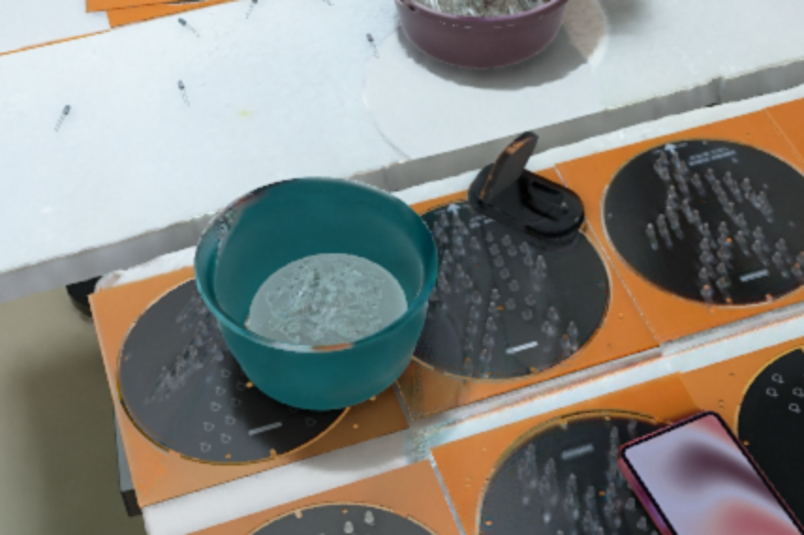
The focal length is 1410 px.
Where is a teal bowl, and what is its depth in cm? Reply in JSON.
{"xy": [258, 229], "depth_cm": 109.1}
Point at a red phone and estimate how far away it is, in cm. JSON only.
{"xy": [680, 477], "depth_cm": 98.1}
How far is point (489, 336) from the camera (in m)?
1.08
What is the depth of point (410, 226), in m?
1.06
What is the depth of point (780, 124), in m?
1.25
